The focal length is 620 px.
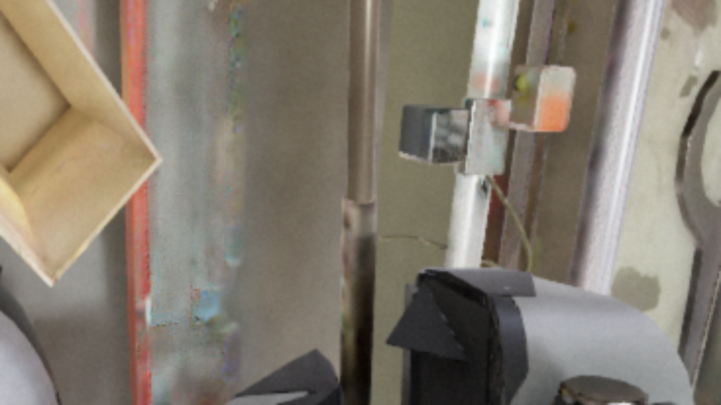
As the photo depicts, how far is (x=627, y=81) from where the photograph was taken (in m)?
0.337

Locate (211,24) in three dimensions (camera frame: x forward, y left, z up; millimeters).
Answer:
(761, 185, 218)

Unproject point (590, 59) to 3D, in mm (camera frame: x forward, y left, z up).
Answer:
(358, -127, 79)

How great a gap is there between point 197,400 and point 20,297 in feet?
0.975

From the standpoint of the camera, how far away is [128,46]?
70.6cm

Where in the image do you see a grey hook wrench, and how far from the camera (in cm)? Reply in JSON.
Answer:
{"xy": [702, 211], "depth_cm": 49.0}

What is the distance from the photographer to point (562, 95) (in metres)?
0.307

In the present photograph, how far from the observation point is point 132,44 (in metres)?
0.707

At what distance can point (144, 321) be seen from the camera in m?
0.790

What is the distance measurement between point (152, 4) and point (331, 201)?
0.364 meters

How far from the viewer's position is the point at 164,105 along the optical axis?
750mm

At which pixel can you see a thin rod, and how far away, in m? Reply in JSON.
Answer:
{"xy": [350, 311], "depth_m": 0.098}

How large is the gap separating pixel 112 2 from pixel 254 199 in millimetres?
337

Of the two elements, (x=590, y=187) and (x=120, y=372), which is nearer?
(x=590, y=187)

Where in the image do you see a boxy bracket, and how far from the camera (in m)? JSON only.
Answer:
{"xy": [551, 113], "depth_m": 0.306}

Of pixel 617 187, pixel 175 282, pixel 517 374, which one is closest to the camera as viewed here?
pixel 517 374

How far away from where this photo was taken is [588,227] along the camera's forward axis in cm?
35.8

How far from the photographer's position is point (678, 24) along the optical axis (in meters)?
0.431

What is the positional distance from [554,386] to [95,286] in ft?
3.154

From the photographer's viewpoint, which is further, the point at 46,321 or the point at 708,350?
the point at 46,321
